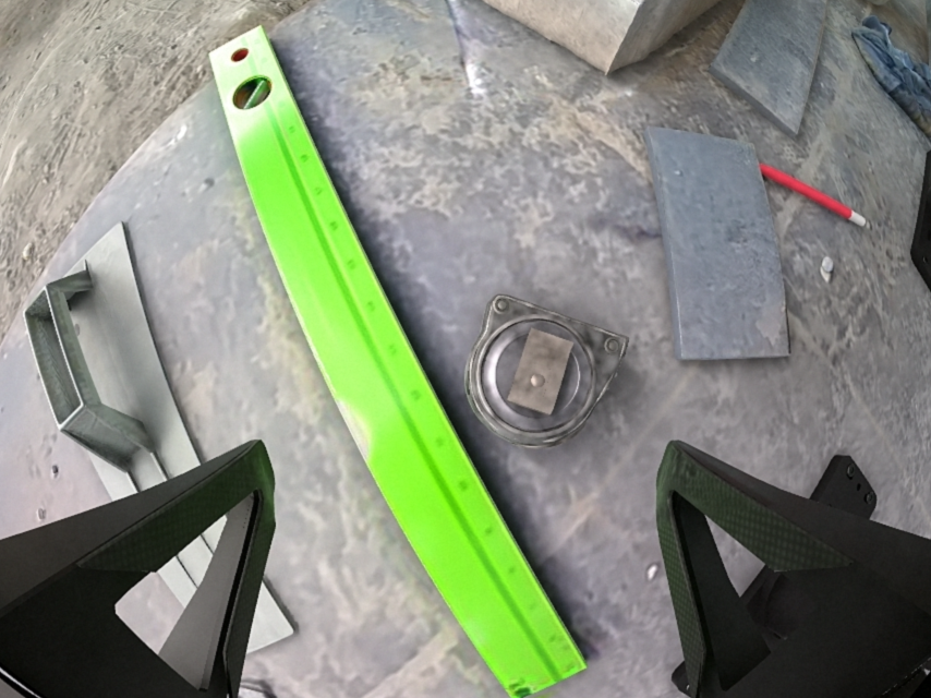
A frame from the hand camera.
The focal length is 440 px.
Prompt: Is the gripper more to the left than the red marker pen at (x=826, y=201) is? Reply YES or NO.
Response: YES.

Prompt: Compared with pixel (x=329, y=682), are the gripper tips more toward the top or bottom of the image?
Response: Top.

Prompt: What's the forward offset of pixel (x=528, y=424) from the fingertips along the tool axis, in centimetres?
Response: ~8.7 centimetres.

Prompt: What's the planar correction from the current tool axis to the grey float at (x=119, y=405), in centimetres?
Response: Left: 22.5 centimetres, down: 7.2 centimetres.

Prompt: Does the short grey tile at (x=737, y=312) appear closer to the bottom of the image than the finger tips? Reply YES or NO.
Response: NO.

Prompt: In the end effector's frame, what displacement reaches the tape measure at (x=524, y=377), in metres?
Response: Right: 0.028 metres, down: 0.032 metres, forward: 0.094 metres.

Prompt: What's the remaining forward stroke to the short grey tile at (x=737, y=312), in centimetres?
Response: ~14.2 centimetres.

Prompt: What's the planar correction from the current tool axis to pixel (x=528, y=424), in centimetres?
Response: Right: 3.0 centimetres, down: 5.3 centimetres.

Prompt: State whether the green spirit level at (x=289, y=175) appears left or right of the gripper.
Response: Left.

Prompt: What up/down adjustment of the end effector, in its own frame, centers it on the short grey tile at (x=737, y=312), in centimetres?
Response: Down: 2.1 centimetres.

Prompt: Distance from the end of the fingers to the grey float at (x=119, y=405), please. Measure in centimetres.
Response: ~26.2 centimetres.

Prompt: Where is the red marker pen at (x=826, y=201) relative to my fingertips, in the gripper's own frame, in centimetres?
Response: Right: 28.5 centimetres, up: 5.2 centimetres, forward: 19.4 centimetres.

